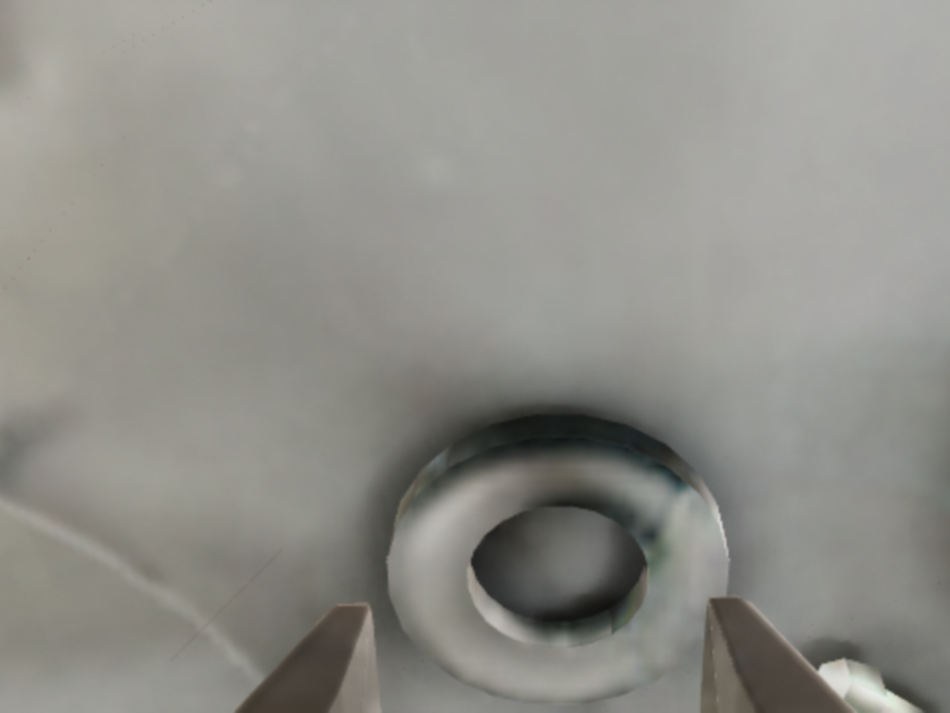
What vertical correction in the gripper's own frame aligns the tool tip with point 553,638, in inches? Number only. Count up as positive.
-0.5
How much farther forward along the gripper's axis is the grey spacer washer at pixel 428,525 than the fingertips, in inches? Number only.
0.6
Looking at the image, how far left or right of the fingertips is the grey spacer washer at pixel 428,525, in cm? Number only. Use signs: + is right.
-1.0
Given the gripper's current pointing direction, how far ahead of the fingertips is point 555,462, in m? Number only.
0.015
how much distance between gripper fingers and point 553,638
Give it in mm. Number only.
21
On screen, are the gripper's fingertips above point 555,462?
no
